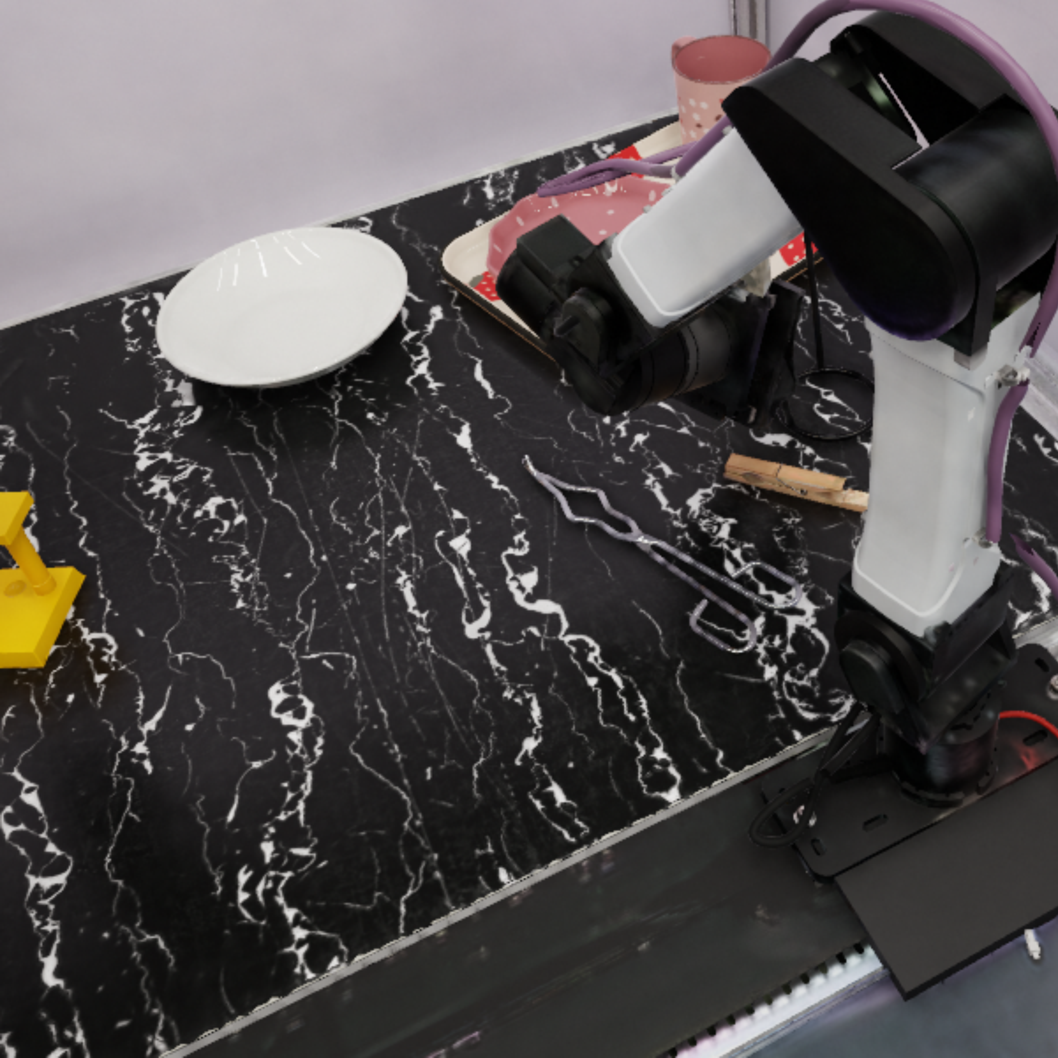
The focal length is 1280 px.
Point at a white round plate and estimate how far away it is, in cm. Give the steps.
Position in the image: (251, 314)
Endpoints: (157, 340), (407, 277)
Size in the image = √((407 - 157)² + (340 - 277)²) = 258 px
Real size ≈ 20.8 cm
Distance = focal length · real size / size in the image = 1280 · 20.8 / 258 = 103.2 cm
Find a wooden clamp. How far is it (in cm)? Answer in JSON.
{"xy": [822, 485], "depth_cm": 90.7}
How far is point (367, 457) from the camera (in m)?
0.986
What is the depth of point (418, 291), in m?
1.138
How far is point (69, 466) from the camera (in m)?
1.003
